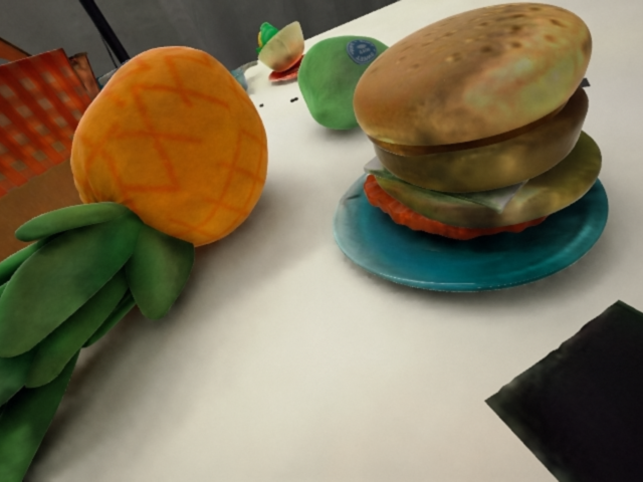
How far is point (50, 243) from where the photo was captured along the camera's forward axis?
0.281ft

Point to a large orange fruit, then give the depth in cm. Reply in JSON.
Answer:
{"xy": [169, 149], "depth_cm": 10.1}

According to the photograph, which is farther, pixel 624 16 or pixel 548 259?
pixel 624 16

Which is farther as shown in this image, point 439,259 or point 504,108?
point 439,259

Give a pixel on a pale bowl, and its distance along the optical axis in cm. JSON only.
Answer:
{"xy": [286, 52], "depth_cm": 39.2}

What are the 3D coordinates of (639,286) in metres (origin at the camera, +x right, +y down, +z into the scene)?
(0.093, 0.013, 0.077)

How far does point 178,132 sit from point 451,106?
95 millimetres

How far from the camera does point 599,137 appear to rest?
0.13 metres

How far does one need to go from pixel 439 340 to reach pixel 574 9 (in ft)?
1.32

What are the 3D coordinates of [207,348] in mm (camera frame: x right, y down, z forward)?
(-44, 42, 103)

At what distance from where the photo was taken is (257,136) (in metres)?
0.13

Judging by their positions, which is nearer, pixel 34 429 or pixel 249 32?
pixel 34 429

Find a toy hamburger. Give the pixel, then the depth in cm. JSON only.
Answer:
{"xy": [509, 164], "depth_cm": 7.5}

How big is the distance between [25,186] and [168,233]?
10.4 centimetres

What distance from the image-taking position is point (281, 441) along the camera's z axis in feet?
0.24

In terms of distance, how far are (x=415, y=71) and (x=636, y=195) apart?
0.10 metres

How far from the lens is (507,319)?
80 millimetres

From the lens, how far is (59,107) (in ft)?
0.49

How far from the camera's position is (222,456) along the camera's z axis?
2.98 inches

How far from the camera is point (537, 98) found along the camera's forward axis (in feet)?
0.22
